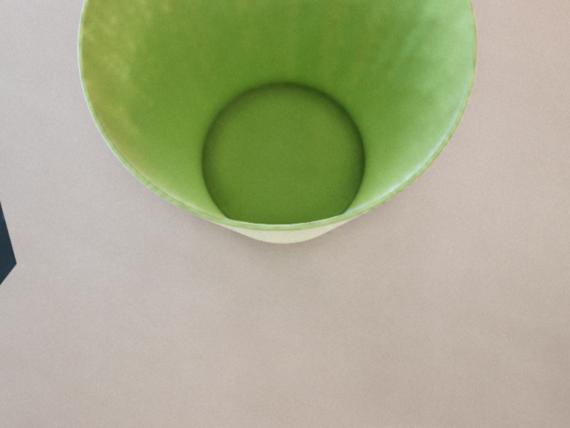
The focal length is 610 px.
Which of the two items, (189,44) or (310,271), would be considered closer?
(189,44)

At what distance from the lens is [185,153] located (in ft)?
0.576

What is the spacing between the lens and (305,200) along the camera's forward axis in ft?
0.627

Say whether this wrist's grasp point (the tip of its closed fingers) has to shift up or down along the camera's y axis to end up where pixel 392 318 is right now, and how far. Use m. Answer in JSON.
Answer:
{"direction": "down", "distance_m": 0.035}

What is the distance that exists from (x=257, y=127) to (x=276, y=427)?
0.304 feet

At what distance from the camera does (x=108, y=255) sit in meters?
0.191

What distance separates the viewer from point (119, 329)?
0.610 ft

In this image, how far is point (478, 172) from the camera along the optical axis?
195 mm

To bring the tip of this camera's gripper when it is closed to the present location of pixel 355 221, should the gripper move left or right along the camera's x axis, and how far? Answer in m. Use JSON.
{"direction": "right", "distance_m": 0.020}

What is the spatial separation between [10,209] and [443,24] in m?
0.143

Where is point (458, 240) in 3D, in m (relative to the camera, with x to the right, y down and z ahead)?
(0.055, 0.008, 0.190)

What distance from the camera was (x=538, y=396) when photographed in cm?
18.0

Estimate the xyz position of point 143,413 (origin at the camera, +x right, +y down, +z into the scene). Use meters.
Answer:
(-0.042, 0.059, 0.181)

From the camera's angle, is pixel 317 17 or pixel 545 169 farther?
pixel 545 169

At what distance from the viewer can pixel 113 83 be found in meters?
0.128

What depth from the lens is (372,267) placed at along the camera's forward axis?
18.9cm

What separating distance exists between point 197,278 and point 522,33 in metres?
0.136

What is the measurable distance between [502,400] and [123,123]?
0.440 ft

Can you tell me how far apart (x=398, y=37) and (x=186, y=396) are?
0.118 m

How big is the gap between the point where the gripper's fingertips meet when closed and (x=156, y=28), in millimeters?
71

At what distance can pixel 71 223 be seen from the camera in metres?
0.193

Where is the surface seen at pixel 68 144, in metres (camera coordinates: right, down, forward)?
(-0.070, -0.022, 0.198)

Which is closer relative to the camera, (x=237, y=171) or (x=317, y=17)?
(x=317, y=17)

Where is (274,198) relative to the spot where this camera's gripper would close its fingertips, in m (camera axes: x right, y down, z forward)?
(-0.005, -0.002, 0.095)
